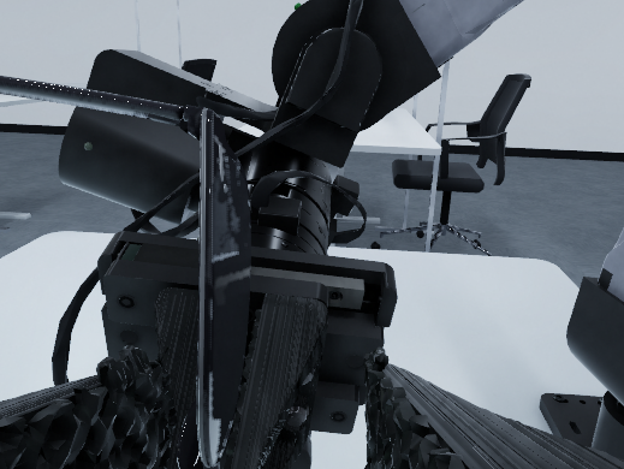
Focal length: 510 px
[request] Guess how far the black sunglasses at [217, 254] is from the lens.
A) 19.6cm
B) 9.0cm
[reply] B
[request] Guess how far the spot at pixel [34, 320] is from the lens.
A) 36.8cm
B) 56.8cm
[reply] B
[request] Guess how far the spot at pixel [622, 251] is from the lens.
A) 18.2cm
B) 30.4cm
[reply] B
